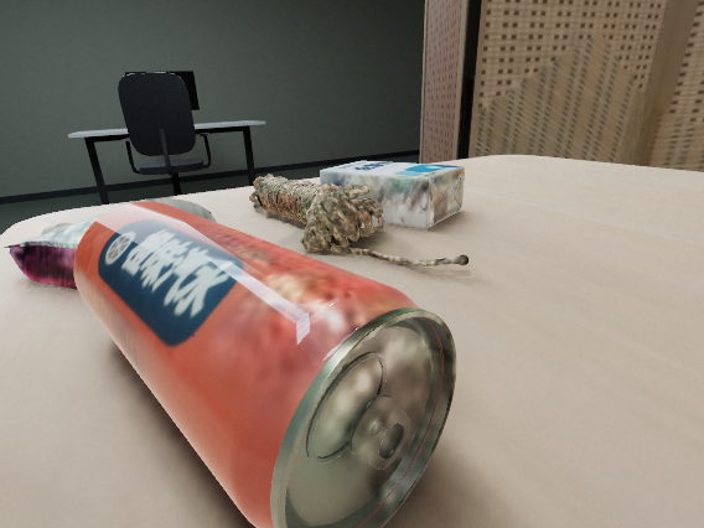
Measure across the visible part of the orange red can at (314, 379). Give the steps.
Actual size ≈ 10.4 cm
Edge pixels: (190, 213), (405, 500)
Size in the image = √((405 - 190)² + (500 - 213)²) = 359 px
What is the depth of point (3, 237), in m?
0.336
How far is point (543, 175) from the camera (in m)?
0.469
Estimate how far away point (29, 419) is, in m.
0.128
